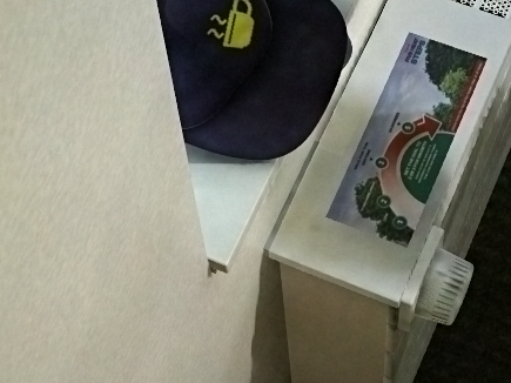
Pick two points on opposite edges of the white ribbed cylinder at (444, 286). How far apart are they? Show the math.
Physical span ~ 6.1 cm
Edge pixels: (431, 320), (457, 256)
Span in the image = sqrt((457 - 431)**2 + (320 - 256)**2) = 69 px
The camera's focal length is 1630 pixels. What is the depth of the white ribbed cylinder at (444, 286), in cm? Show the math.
Distance = focal length * physical span / span in the image = 1630 * 6.1 / 69 = 144.1 cm
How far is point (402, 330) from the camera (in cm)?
151.4
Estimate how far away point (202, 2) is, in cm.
125.1
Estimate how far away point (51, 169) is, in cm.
85.2
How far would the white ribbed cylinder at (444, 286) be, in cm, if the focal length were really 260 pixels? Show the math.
Distance = focal length * physical span / span in the image = 260 * 6.1 / 69 = 23.0 cm
